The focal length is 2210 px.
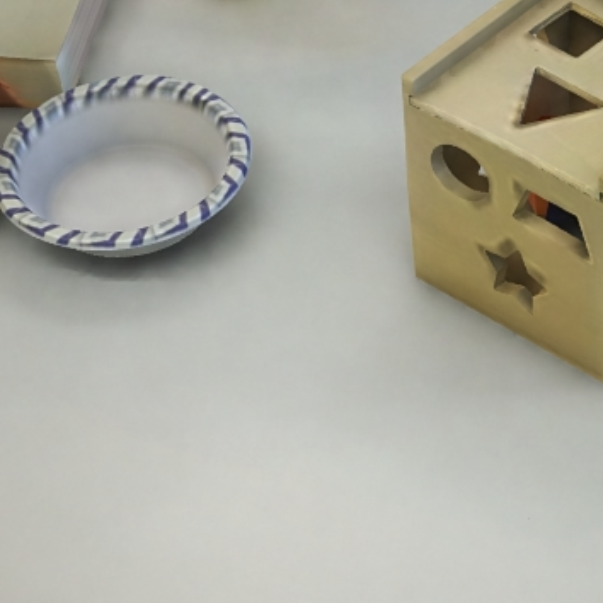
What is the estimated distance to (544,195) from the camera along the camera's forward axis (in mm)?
1117

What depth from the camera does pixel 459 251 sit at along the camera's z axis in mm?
1198

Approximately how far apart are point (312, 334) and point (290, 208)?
0.350 ft

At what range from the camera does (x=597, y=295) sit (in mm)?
1130

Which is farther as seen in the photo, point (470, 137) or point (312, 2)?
point (312, 2)

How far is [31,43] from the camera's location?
1365 mm

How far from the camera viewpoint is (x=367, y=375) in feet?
3.907

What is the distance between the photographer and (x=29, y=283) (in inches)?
49.99

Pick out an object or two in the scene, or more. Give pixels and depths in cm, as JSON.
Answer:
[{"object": "round white dish", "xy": [111, 179], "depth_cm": 132.8}, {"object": "wooden shape sorter cube", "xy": [595, 312], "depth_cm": 113.9}]

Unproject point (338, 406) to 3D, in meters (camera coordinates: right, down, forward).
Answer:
(0.019, 0.056, 1.176)

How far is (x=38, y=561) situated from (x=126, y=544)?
0.045 metres

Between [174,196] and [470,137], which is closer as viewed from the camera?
[470,137]

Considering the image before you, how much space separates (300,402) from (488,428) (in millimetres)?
102

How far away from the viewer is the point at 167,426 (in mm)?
1178

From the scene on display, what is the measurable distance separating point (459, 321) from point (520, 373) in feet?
0.174

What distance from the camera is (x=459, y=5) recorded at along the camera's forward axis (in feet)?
4.659

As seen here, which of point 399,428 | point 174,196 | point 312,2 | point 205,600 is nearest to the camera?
point 205,600

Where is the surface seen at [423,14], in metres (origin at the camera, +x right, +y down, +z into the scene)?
(0.078, -0.183, 1.417)
